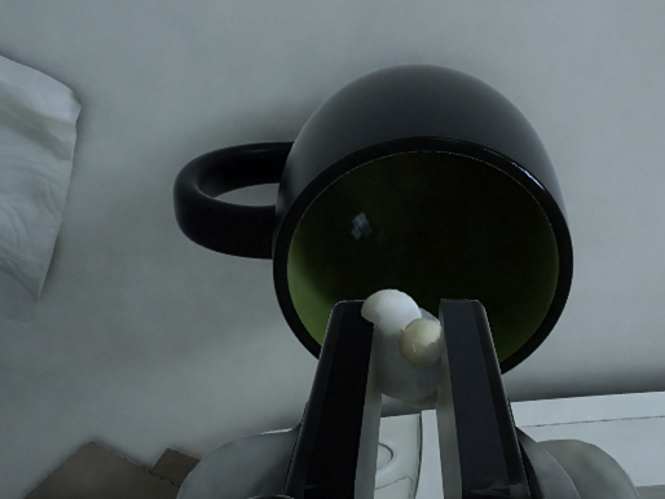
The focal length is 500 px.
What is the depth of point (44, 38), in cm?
21.5
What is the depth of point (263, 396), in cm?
31.3
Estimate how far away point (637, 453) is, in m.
0.256
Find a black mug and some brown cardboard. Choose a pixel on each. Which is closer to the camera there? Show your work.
Black mug: at (418, 211), depth: about 24.6 cm
Brown cardboard: at (93, 472), depth: about 33.7 cm
Depths: 24.6 < 33.7
Closer: black mug
